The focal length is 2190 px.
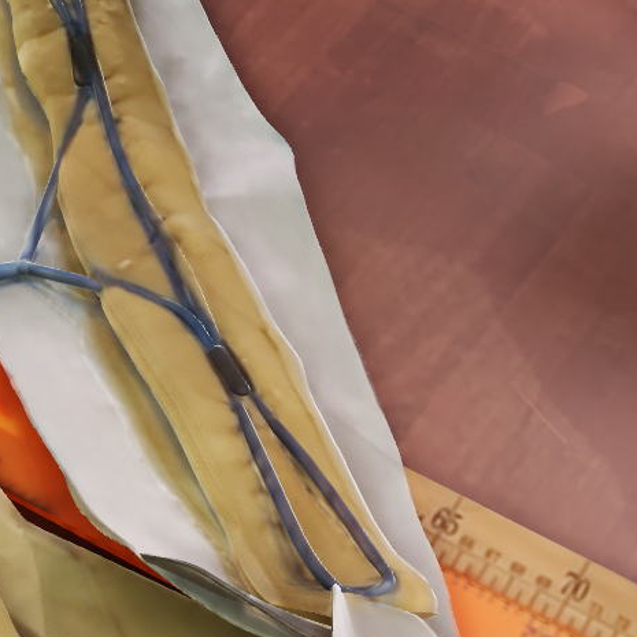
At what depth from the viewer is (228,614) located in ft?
2.33

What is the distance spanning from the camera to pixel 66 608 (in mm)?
732

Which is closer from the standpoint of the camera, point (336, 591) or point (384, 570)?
point (336, 591)

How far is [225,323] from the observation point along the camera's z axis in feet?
2.61

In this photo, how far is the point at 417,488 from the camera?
31.02 inches

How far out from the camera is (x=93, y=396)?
0.78 meters

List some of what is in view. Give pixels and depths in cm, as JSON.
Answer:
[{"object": "padded fabric panel", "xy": [160, 204], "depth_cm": 83.1}]

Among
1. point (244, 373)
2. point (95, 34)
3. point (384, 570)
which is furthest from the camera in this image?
point (95, 34)

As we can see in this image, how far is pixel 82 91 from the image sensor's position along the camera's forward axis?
86.8 cm

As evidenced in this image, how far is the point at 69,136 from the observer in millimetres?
856

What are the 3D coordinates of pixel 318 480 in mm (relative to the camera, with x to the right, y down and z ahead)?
(0, 55, 747)

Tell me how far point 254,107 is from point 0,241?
121 mm

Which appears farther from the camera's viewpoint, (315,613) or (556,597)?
(556,597)

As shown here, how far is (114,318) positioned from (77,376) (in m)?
0.03

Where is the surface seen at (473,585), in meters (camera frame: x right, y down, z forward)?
(0.054, 0.093, 0.766)

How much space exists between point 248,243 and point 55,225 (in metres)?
0.08

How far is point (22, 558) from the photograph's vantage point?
73.8 centimetres

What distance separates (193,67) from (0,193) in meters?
0.10
